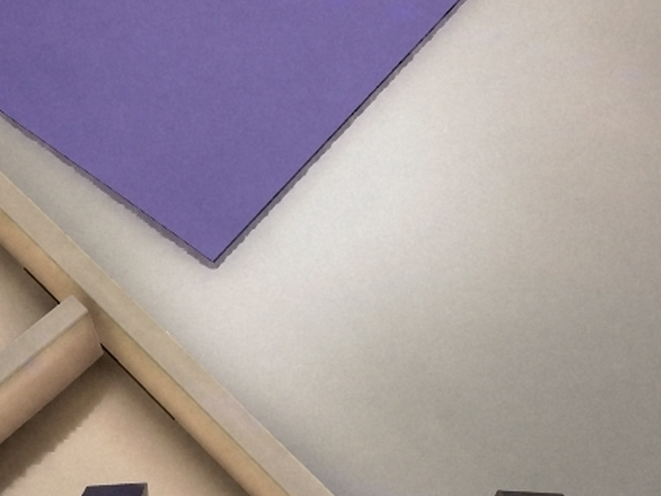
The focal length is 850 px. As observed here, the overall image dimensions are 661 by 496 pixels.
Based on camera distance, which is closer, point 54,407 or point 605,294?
point 54,407

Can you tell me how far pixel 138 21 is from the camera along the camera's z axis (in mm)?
247

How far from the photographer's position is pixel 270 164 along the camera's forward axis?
0.740 feet

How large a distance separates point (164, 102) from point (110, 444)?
0.096 meters

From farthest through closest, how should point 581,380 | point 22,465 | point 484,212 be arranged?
point 484,212 → point 581,380 → point 22,465

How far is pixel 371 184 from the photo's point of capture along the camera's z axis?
22.9 cm

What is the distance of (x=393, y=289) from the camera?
21.4 cm

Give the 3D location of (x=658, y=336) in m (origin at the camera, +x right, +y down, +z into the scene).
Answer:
(0.080, 0.022, 0.214)

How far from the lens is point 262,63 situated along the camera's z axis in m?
0.243

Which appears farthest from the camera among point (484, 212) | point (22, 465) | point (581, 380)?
point (484, 212)

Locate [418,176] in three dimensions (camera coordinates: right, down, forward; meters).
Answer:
(0.023, -0.019, 0.231)

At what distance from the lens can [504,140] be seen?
23.9 cm

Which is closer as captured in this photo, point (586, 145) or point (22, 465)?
point (22, 465)

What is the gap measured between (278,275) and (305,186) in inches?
1.09

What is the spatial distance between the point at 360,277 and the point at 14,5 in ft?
0.426

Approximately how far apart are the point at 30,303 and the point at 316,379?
70 mm

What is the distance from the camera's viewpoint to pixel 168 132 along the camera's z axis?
228mm

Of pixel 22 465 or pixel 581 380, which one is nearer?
pixel 22 465

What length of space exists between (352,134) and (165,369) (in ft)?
0.316

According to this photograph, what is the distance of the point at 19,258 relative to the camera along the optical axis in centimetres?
20.1

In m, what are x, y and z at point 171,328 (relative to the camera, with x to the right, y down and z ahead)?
(-0.038, 0.019, 0.203)

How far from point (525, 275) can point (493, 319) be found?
0.016 metres

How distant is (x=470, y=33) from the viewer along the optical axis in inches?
10.15
